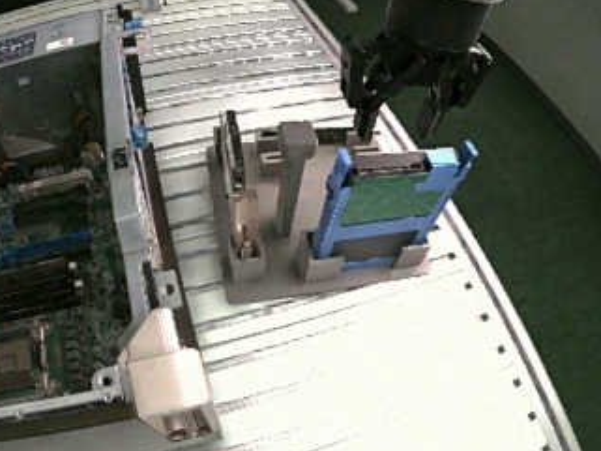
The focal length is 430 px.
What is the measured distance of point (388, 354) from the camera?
407 mm

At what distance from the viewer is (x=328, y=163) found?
1.687 ft

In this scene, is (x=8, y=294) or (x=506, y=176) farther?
(x=506, y=176)

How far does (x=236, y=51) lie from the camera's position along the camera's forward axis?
0.645 metres

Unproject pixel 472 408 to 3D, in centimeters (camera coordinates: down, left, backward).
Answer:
(18.2, -17.4, -38.1)

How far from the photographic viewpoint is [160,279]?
0.780 feet

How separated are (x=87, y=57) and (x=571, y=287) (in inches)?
69.34

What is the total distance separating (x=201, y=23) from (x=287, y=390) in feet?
2.030

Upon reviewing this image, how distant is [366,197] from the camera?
328mm

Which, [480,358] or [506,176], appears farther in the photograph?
[506,176]

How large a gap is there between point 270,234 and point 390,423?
0.731 feet

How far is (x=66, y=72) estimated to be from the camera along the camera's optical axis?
36.5cm

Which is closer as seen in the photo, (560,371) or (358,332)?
(358,332)

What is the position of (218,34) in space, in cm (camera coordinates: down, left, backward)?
(-32.4, 13.6, -67.1)

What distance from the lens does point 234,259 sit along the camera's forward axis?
37.9cm

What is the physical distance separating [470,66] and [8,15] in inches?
35.23

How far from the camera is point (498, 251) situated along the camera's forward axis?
153.3cm
